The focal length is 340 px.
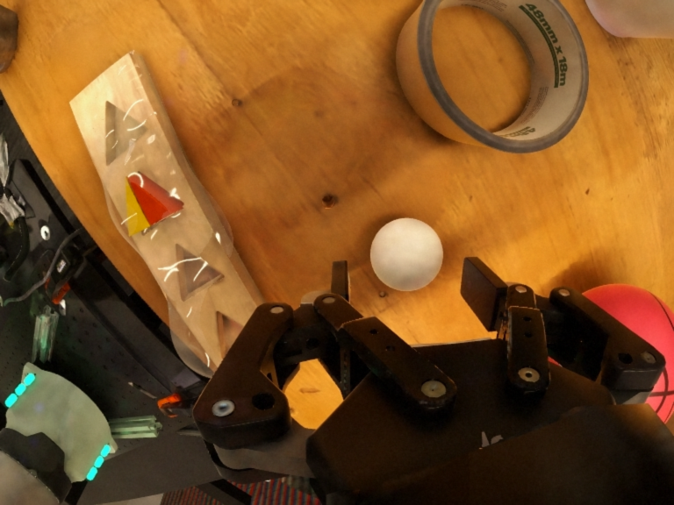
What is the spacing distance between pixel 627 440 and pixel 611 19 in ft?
0.789

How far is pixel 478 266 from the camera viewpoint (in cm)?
14.8

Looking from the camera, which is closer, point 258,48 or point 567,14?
point 567,14

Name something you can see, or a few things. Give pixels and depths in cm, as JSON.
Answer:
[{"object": "grey tape roll", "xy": [549, 90], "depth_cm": 14.5}, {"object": "wooden board", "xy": [160, 213], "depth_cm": 16.3}, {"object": "white ball", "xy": [415, 259], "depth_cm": 16.3}]

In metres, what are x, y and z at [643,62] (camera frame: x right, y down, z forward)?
(0.227, -0.141, 0.150)

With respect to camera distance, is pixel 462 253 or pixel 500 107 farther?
pixel 462 253

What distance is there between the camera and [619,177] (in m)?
0.184

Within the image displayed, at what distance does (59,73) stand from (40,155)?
0.201 ft

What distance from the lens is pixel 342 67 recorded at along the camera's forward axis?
6.48 inches

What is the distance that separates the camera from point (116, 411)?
0.407 metres

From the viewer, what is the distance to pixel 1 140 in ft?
0.849

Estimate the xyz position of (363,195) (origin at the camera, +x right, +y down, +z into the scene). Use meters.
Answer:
(0.015, -0.033, 0.191)

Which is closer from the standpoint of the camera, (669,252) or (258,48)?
(258,48)

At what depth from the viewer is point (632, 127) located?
170 millimetres

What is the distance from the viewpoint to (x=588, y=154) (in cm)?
17.9

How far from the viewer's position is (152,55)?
0.515ft

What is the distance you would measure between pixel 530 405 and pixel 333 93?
6.58 inches

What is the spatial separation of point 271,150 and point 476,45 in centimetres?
13.3
